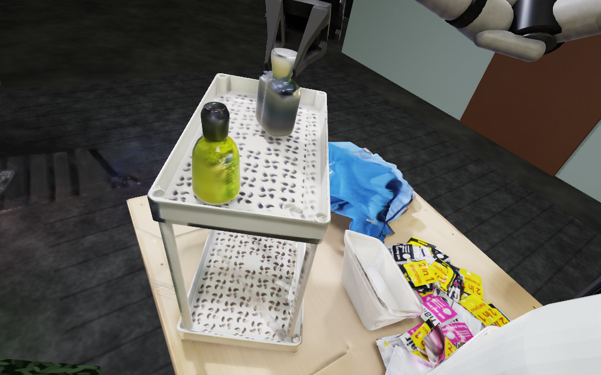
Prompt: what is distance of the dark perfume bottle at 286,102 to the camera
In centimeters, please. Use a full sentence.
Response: Relative to the camera, the dark perfume bottle at 286,102 sits at a depth of 40.4 cm.

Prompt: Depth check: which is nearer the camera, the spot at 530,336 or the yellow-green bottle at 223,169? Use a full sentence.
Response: When the spot at 530,336 and the yellow-green bottle at 223,169 are compared by distance to the camera, the closer is the spot at 530,336.

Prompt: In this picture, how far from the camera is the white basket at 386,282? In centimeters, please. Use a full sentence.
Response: From the viewpoint of this photo, the white basket at 386,282 is 58.6 cm away.

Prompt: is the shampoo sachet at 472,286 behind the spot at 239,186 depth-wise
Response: yes

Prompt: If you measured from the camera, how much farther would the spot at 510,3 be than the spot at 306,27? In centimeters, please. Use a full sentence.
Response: The range offset of the spot at 510,3 beyond the spot at 306,27 is 15.9 cm.

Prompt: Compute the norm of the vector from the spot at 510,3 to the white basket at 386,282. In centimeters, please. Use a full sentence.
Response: The spot at 510,3 and the white basket at 386,282 sit about 50.1 cm from each other.

